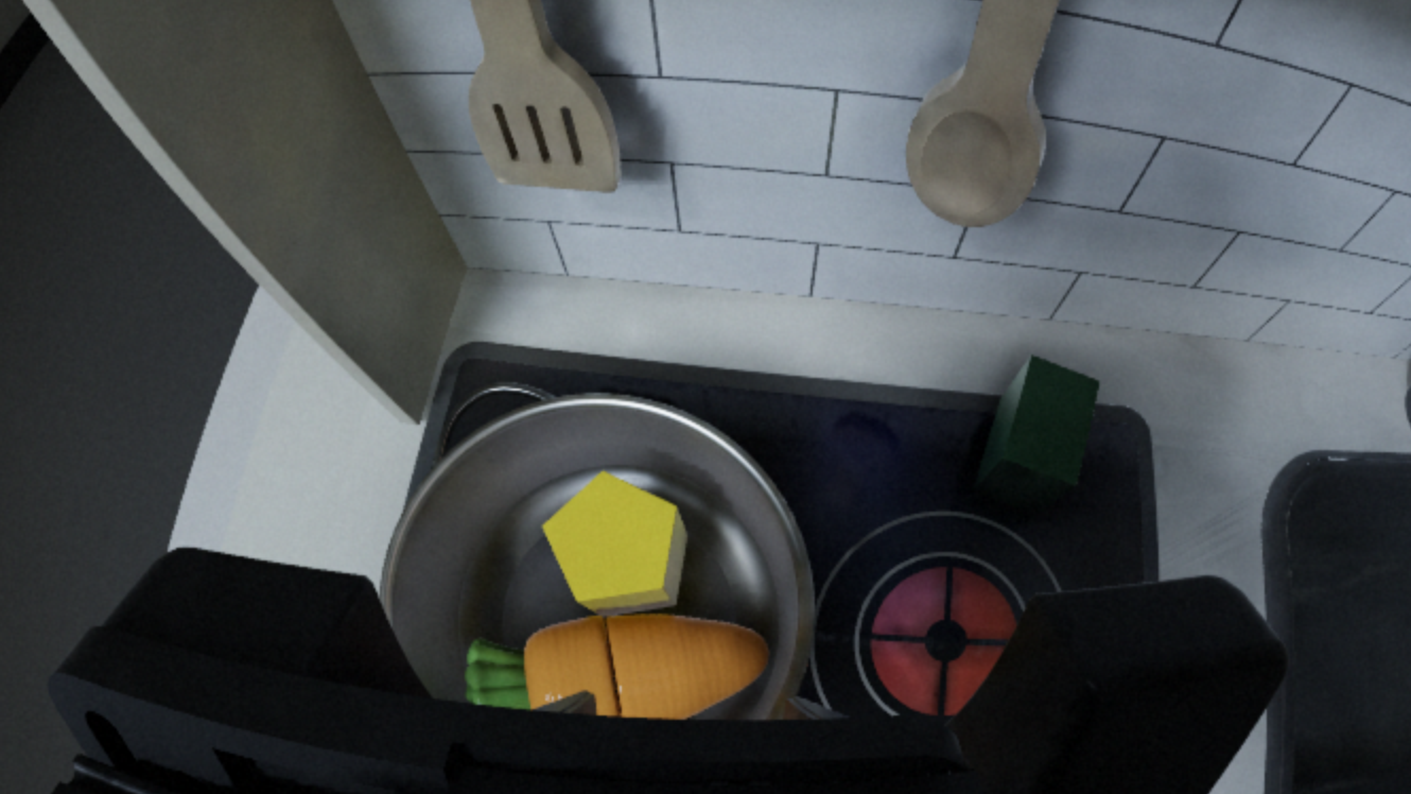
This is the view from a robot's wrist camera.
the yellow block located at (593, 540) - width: 3.8 cm.
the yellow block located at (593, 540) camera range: 21.0 cm.
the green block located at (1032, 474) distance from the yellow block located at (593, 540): 13.5 cm.
